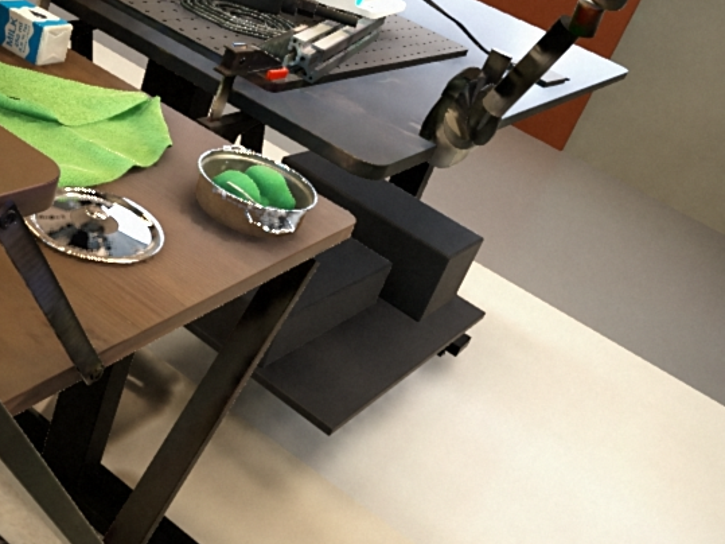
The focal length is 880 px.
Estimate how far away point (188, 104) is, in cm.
102.7
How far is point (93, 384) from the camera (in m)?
1.22
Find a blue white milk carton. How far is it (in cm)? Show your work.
Pixel: (42, 31)
Edge pixels: (4, 46), (28, 2)
Size in the image = sqrt((28 - 4)**2 + (46 - 2)**2) = 50 px
Actual size ~ 5.1 cm
Depth = focal length * actual size / size in the image = 880 * 5.1 / 50 = 89.8 cm
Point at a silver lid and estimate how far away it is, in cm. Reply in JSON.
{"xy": [112, 225], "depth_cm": 61.7}
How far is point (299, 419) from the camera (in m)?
1.70
